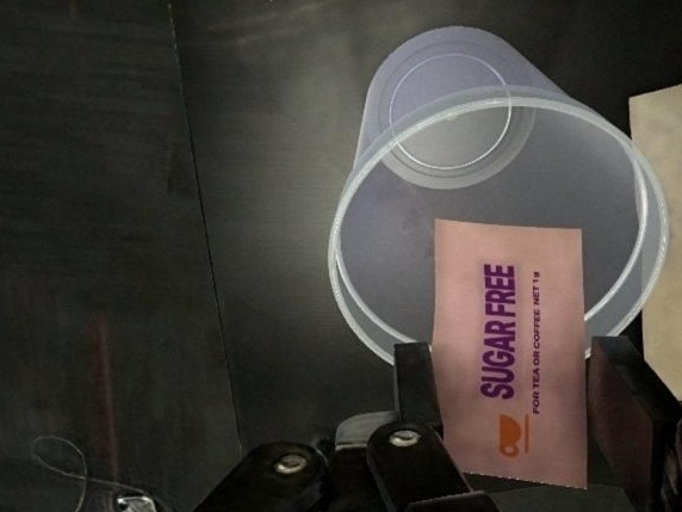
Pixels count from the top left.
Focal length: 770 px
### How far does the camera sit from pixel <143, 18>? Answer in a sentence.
It's roughly 1271 millimetres from the lens.

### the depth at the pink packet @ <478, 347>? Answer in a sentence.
It's roughly 176 millimetres from the lens.

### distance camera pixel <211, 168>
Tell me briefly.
319 millimetres, roughly.

